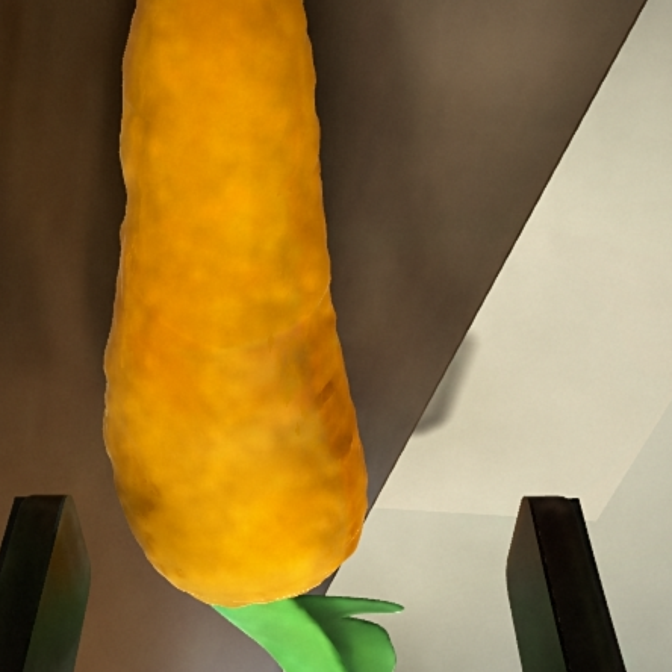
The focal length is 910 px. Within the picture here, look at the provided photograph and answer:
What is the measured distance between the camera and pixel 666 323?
1.135 meters

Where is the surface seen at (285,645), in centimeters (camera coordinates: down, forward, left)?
(5.9, 17.1, 1.0)

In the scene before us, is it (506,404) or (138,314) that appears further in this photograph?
(506,404)

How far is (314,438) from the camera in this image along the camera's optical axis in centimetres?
12.9

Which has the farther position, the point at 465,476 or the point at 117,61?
the point at 465,476

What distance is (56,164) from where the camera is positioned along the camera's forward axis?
0.426 feet

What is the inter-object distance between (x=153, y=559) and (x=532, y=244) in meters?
0.944

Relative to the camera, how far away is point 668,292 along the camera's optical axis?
3.617 feet

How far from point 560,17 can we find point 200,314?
6.0 cm

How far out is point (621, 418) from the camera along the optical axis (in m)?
1.249

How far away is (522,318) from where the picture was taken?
111.4cm

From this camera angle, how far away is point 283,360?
0.398ft

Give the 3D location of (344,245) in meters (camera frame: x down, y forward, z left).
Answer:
(-0.014, 0.143, -0.001)

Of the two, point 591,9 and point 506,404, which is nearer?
point 591,9

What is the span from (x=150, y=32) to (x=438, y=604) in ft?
5.023

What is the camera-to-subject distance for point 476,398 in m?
1.203

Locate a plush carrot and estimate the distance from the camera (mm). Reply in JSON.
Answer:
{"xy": [199, 241], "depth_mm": 110}

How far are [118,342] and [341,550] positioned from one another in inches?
1.91
